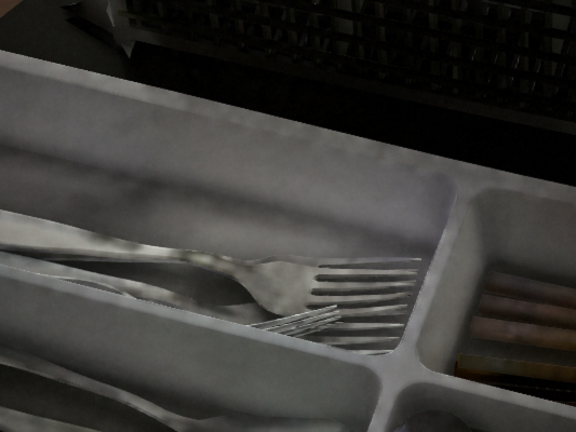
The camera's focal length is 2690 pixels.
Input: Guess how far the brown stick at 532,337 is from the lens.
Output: The depth is 1.000 m.
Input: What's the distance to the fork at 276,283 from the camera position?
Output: 1.021 m from the camera.
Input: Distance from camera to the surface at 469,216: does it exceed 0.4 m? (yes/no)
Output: Yes.
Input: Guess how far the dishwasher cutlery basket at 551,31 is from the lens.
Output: That's 1.012 m.
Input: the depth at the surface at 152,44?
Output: 1.110 m or so.
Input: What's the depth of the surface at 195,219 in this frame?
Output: Roughly 1.049 m from the viewpoint.
